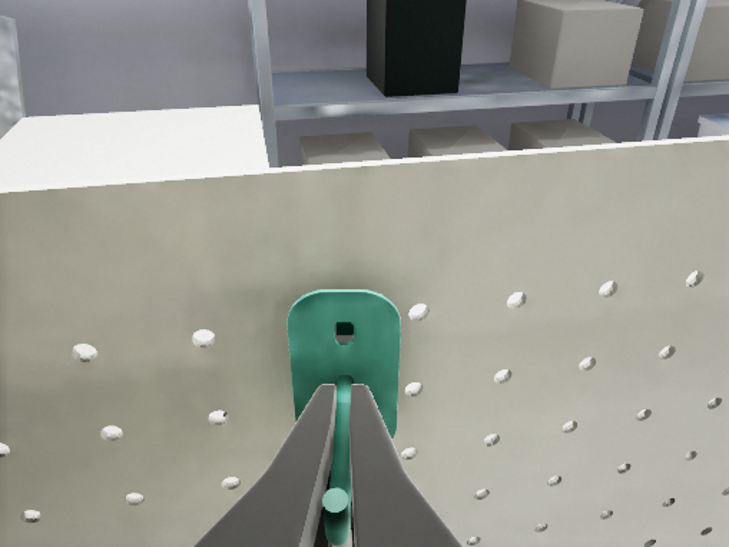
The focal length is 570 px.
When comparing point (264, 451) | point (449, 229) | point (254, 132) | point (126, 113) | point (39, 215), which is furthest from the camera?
point (126, 113)

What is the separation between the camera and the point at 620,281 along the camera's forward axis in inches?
5.83

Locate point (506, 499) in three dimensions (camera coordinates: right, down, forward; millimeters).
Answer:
(48, 76, 190)

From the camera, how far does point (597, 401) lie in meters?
0.173

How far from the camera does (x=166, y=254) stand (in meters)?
0.118

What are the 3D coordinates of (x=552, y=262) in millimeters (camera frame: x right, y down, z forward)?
(46, -3, 140)

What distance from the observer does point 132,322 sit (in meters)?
0.125

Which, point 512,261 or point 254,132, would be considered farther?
point 254,132

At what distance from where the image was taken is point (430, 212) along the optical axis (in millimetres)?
126

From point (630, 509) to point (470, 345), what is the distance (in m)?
0.116

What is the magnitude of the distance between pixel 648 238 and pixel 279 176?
93 millimetres

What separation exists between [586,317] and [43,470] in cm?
14.6

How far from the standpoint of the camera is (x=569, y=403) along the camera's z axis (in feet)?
0.558

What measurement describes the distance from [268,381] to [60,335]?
0.048 meters

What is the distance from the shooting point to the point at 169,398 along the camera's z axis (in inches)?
5.45

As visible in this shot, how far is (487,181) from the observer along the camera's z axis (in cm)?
12.4

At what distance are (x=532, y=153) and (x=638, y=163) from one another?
27 millimetres

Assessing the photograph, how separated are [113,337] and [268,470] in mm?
63

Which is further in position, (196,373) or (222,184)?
(196,373)

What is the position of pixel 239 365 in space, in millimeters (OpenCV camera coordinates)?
(-30, 22, 137)

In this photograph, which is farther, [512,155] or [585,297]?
[585,297]

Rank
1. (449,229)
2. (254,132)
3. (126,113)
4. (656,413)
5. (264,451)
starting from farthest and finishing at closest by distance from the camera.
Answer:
(126,113) → (254,132) → (656,413) → (264,451) → (449,229)

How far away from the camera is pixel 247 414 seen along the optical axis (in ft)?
0.480
